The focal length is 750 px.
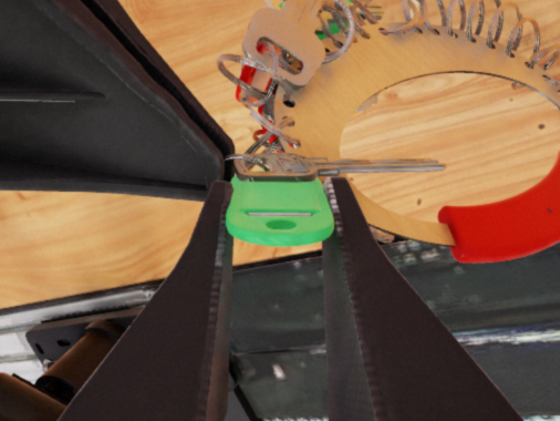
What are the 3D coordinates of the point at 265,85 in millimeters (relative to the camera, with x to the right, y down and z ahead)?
(-5, -42, 254)

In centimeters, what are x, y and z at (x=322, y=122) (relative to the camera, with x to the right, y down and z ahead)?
(1.2, -2.5, 21.3)

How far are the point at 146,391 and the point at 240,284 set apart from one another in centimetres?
36.6

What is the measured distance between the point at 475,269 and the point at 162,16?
0.21 m

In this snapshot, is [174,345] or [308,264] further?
[308,264]

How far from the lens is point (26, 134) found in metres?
0.19

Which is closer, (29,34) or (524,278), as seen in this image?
(29,34)

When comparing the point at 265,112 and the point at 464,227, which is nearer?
the point at 464,227

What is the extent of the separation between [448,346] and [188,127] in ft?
0.28

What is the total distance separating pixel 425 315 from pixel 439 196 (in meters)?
0.26

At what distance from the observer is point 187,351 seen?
122 millimetres

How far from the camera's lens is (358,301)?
0.13 meters

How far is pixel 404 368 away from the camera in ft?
0.40

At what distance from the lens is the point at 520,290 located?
1.264 feet

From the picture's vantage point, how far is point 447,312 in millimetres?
414

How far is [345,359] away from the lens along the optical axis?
14.1cm

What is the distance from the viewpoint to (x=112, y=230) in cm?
52.0
